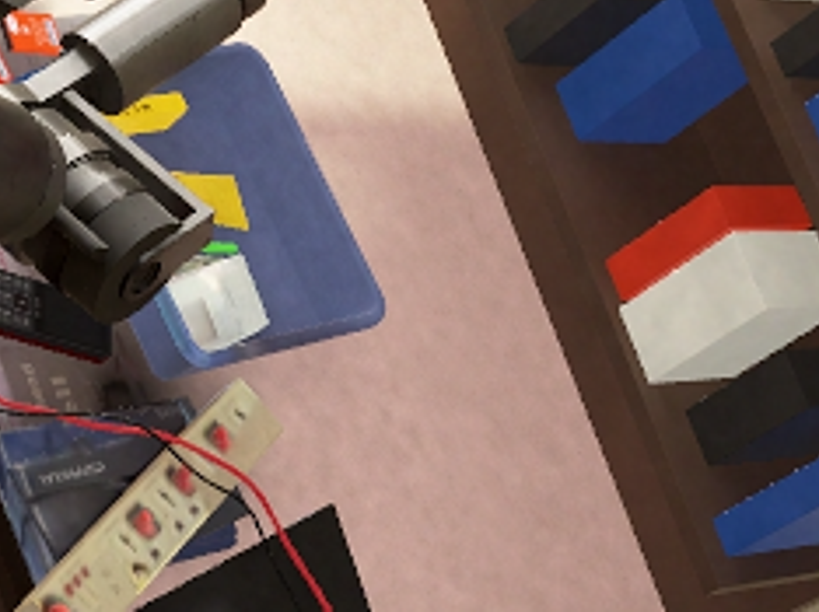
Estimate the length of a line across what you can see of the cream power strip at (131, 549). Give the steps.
Real size ≈ 5.3 cm
Endpoints: (98, 518), (157, 572)
Size in the image = √((157 - 98)² + (572 - 518)²) = 80 px
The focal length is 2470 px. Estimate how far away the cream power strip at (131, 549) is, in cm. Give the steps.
Depth = focal length · real size / size in the image = 2470 · 5.3 / 80 = 163.6 cm
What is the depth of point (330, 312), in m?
1.899
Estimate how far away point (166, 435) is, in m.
1.678
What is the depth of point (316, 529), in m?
1.756
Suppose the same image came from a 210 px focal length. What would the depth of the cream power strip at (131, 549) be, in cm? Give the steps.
Depth = focal length · real size / size in the image = 210 · 5.3 / 80 = 13.9 cm
